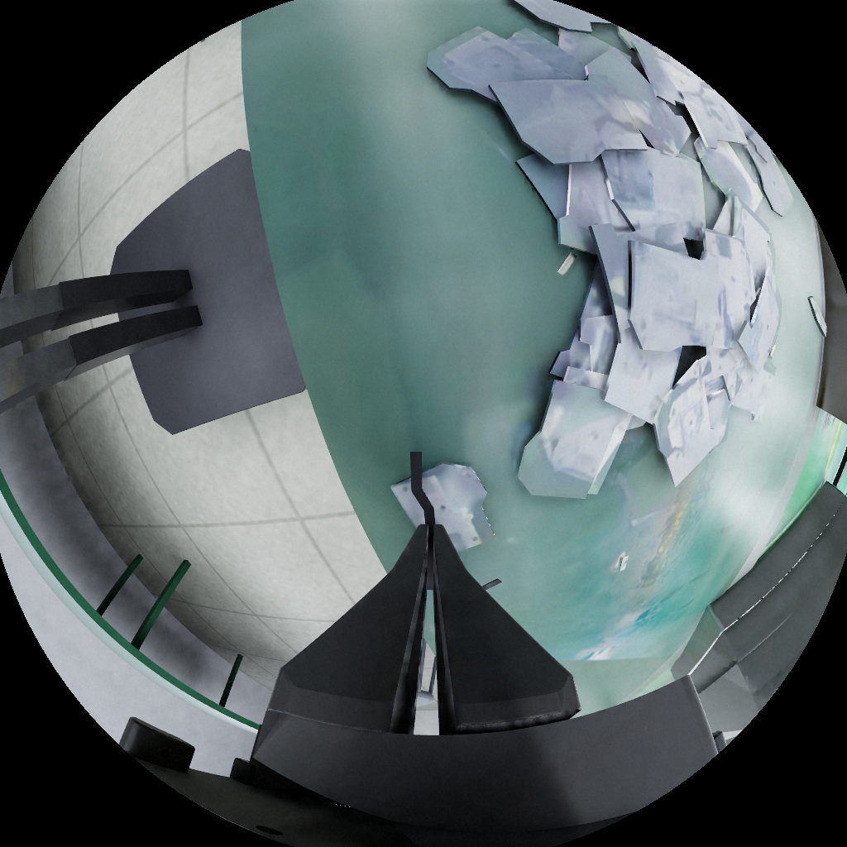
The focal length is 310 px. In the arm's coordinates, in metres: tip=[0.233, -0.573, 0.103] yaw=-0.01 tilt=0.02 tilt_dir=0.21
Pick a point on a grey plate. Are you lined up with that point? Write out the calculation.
Grey plate: pixel (680, 430)
Spot straight below the gripper: (430, 500)
Error right in the image ≈ 0.109 m
Error up in the image ≈ 0.037 m
Image right, in the arm's axes = (cos(yaw), sin(yaw)) = (cos(-0.01), sin(-0.01)) = (1.000, -0.010)
Image up, in the arm's axes = (-sin(yaw), cos(yaw)) = (0.010, 1.000)
Move = error right × image right + error up × image up = 0.109 × (1.000, -0.010) + 0.037 × (0.010, 1.000) = (0.109, 0.036) m
Target = tip + move = (0.233, -0.573) + (0.109, 0.036) = (0.342, -0.537) m
Distance to move = √(0.109² + 0.036²) = 0.115 m
Lined up (within 0.02 m)? 0.115 ≥ 0.02, so no
